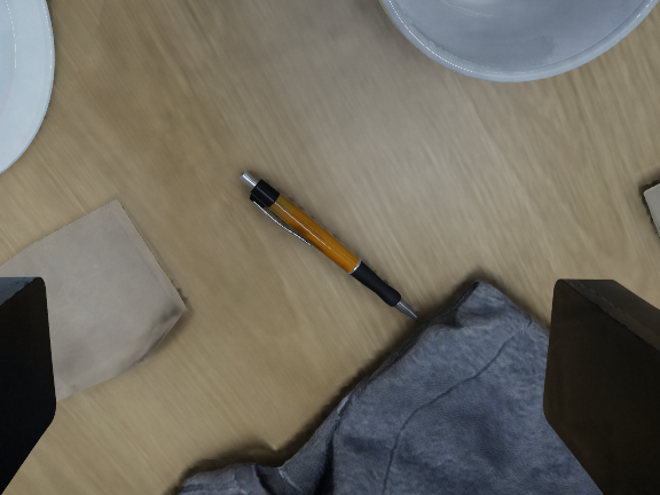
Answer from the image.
Point 315,474 nearer to the lens than point 526,13?
A: Yes B: No
Answer: B
Kindly provide the distance between the orange pen seen at 311,227 and point 315,474.
A: 322 millimeters B: 624 millimeters C: 167 millimeters D: 1206 millimeters
Answer: C
Is the orange pen seen at 311,227 nearer than 670 millimeters to the camera or not?
A: No B: Yes
Answer: B
Say the depth of point 596,296.
A: 81 millimeters B: 37 millimeters
Answer: A
Depth reading at point 398,237?
A: 783 millimeters B: 378 millimeters
Answer: B
Give the depth of point 235,116 relative to the camera.
A: 176 millimeters B: 351 millimeters
Answer: B
